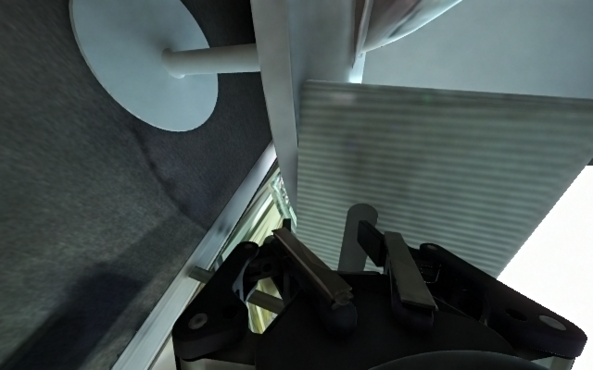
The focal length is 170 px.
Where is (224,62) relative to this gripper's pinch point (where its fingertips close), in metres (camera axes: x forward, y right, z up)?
(0.426, -0.268, 0.455)

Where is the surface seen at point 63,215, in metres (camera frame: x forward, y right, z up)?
(0.512, -0.685, -0.088)

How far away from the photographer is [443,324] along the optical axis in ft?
0.204

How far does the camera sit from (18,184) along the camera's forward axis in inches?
17.13

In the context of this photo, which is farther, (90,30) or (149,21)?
(149,21)

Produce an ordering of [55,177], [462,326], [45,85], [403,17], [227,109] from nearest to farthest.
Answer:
[462,326] < [403,17] < [45,85] < [55,177] < [227,109]

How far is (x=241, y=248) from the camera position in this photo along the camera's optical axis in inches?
4.05

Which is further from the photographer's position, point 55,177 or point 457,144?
point 55,177

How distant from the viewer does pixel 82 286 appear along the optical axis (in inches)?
22.70

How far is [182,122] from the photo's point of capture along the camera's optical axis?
2.598 ft

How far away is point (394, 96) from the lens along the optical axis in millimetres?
114

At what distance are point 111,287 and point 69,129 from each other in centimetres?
56.5

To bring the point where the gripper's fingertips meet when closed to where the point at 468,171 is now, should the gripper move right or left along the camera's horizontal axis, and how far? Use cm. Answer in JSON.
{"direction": "right", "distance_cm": 8.8}

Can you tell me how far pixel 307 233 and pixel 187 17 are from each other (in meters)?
1.056

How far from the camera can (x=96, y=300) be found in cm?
61.6

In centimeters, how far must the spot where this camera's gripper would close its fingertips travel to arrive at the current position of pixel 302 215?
2.3

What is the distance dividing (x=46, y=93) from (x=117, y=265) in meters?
0.580

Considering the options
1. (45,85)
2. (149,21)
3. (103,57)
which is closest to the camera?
(45,85)

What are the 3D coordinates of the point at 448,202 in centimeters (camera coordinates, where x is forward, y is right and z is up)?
(12.6, 11.0, -1.2)

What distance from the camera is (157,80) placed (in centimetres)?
66.4

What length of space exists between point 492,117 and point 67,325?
3.533ft

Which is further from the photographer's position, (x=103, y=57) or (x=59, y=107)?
(x=103, y=57)

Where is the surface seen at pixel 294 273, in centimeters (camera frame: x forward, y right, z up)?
(8.1, -0.1, -4.1)

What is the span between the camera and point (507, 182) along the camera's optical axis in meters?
0.111

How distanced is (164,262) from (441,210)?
1.075m

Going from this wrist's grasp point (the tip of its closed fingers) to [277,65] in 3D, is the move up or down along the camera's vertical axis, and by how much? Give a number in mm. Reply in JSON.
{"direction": "up", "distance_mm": 115}

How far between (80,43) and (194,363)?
0.842 m
